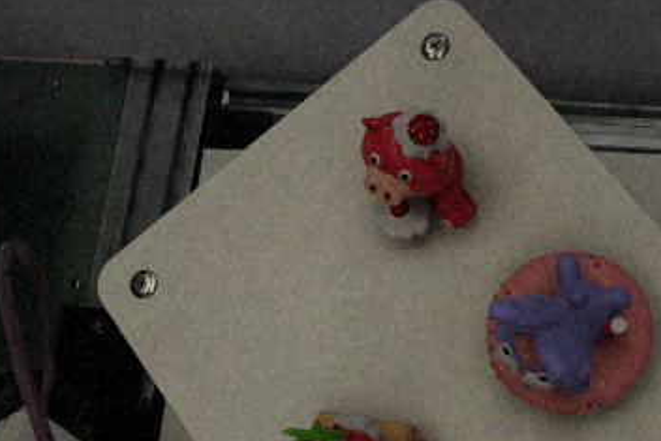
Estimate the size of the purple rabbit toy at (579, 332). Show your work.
Physical size ≈ 6.2 cm
Opposite edges: (486, 332), (653, 332)
Size in the image = 653 − 486 = 167 px
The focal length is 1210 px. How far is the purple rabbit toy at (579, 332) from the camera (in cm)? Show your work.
Depth = focal length × physical size ÷ size in the image = 1210 × 6.2 ÷ 167 = 44.9 cm
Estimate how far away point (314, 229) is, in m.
0.51
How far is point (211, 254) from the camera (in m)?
0.52
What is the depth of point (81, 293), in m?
0.92
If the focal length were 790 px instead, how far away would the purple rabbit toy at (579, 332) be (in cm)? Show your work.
Depth = focal length × physical size ÷ size in the image = 790 × 6.2 ÷ 167 = 29.3 cm
